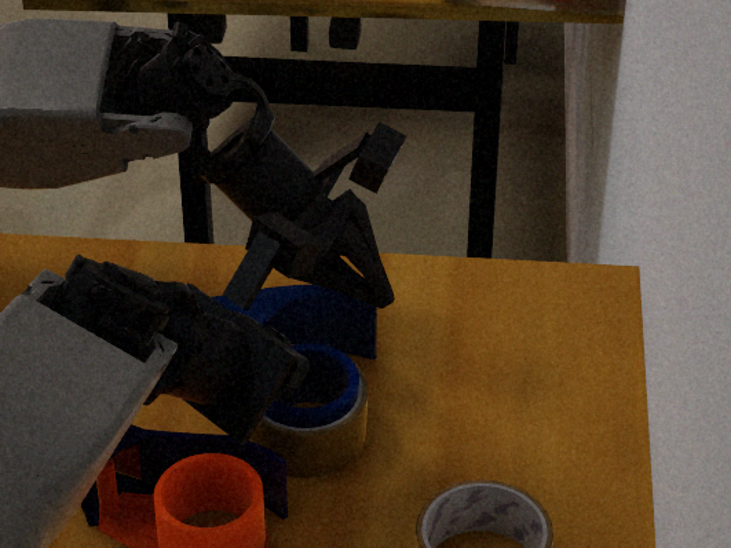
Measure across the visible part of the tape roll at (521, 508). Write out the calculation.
Actual span ≈ 8.4 cm
Edge pixels: (420, 513), (547, 513)
Apparent span = 547 − 420 = 127 px
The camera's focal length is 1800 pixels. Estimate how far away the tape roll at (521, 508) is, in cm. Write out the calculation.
Distance from the camera = focal length × actual span ÷ apparent span = 1800 × 8.4 ÷ 127 = 119.1 cm
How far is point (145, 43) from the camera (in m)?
1.28
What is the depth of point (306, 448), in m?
1.25
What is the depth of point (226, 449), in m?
1.23
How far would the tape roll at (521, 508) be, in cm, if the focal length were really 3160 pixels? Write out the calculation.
Distance from the camera = focal length × actual span ÷ apparent span = 3160 × 8.4 ÷ 127 = 209.0 cm
